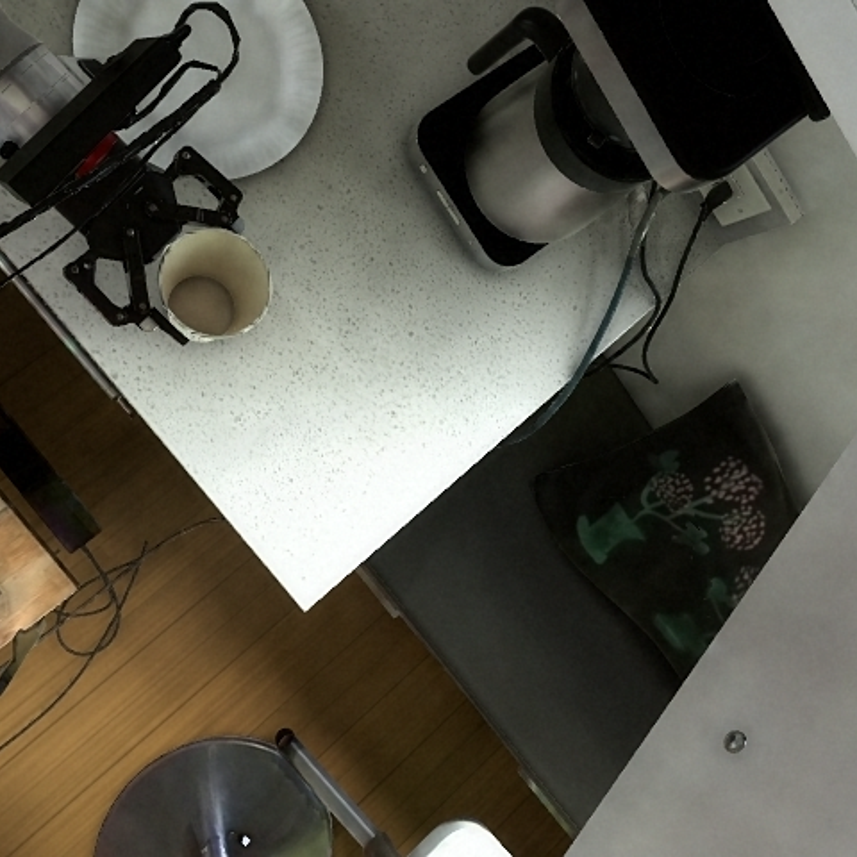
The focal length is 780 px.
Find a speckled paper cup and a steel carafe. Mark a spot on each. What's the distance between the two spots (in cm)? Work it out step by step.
Speckled paper cup: pixel (220, 293), depth ≈ 72.2 cm
Steel carafe: pixel (511, 133), depth ≈ 67.7 cm
Difference in the image plane ≈ 29.3 cm
Depth difference = 72.2 - 67.7 = 4.5 cm
Distance = √(difference in the image plane² + depth difference²) = √(29.3² + 4.5²) = 29.6 cm
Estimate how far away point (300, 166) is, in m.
0.767
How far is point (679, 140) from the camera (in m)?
0.492
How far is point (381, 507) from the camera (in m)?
0.795
